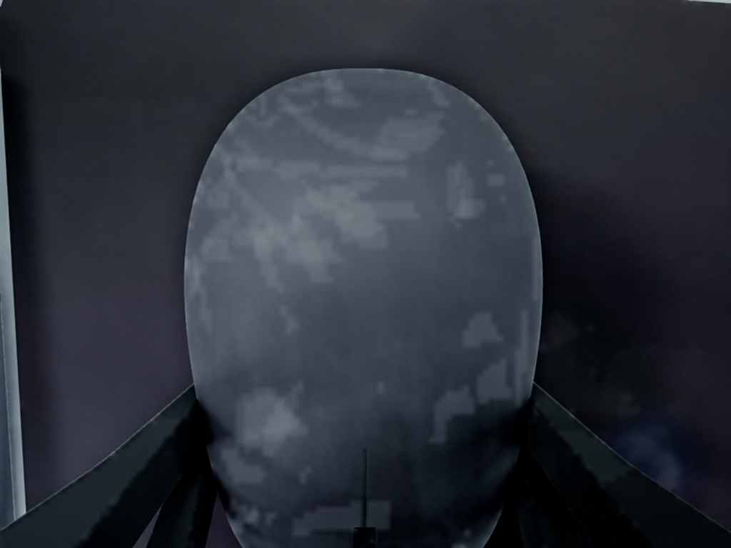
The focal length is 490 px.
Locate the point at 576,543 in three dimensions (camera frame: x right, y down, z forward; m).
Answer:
(0.038, 0.049, 0.089)

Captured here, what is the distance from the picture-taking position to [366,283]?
0.250 ft

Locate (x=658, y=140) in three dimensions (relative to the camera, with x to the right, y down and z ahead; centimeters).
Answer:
(7.1, -3.3, 11.9)

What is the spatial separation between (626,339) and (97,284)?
137 mm

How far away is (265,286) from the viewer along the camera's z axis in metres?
0.078

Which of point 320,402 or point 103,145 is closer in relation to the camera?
point 320,402

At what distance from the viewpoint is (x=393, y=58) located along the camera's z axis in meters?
0.116

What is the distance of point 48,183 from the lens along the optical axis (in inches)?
4.76

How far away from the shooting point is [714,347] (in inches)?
5.03

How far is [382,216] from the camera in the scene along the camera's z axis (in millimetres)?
76

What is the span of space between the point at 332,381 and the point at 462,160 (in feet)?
0.136

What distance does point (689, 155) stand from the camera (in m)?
0.120

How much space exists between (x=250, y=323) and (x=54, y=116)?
83 millimetres

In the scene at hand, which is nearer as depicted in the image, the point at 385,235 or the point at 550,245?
the point at 385,235

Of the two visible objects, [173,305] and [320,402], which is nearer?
[320,402]

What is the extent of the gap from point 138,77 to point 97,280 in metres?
0.051

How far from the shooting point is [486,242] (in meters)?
0.079

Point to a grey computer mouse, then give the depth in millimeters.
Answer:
(307, 328), 77 millimeters
